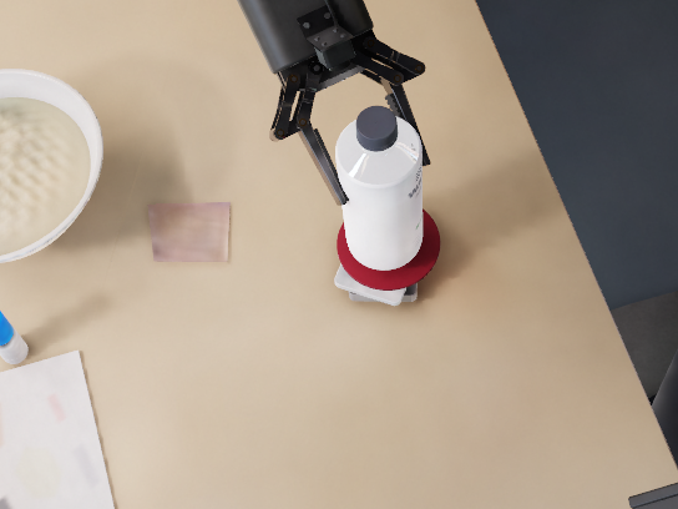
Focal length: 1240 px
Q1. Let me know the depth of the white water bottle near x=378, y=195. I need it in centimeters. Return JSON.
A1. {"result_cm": 96.2}

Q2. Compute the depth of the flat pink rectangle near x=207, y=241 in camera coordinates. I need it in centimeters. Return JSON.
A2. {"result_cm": 116.1}

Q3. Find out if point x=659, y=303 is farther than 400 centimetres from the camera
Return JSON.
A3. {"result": false}

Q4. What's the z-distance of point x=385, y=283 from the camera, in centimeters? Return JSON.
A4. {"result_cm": 110.0}

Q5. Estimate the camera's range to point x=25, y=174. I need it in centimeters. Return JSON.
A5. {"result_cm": 111.7}

